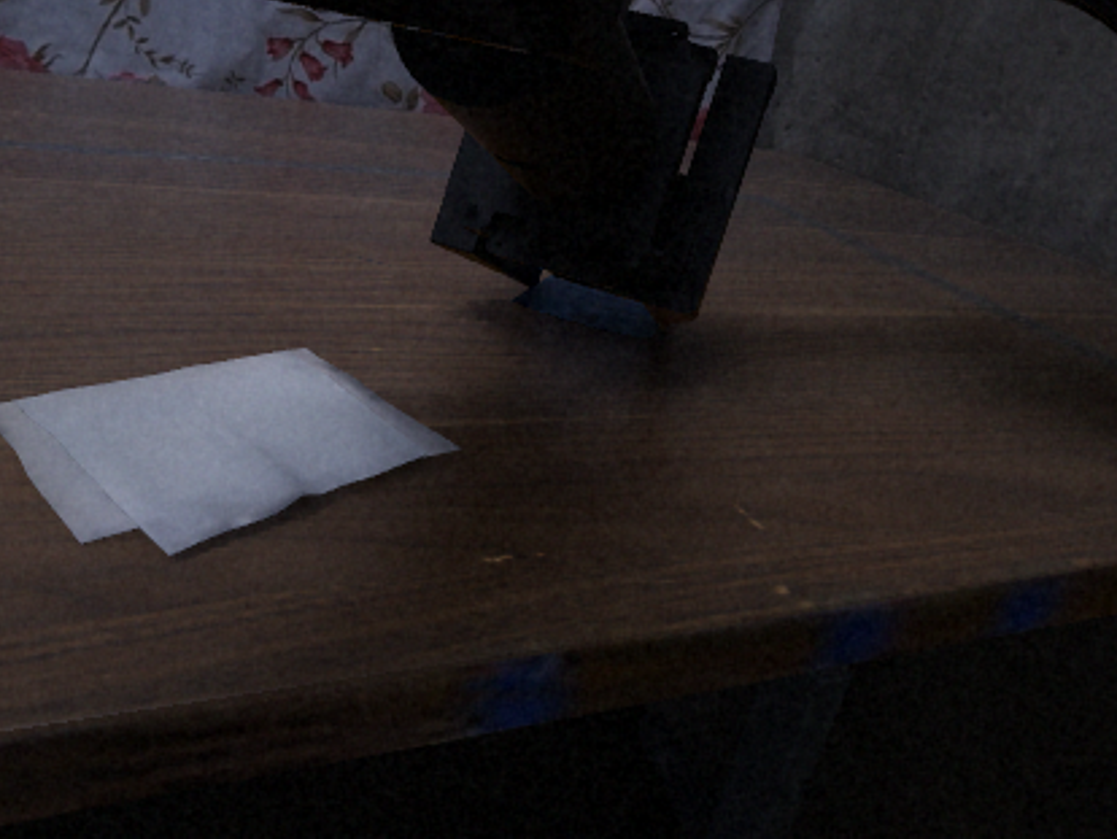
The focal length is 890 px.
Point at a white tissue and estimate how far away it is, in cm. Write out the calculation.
Position in the image: (74, 443)
Edges: (35, 487), (413, 418)
Apparent size = sqrt((413 - 35)^2 + (487 - 418)^2) = 384 px
True size ≈ 10.9 cm
Depth = focal length * true size / apparent size = 890 * 10.9 / 384 = 25.3 cm
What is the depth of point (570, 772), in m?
1.28
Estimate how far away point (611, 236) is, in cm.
32.3
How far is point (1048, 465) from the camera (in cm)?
34.8
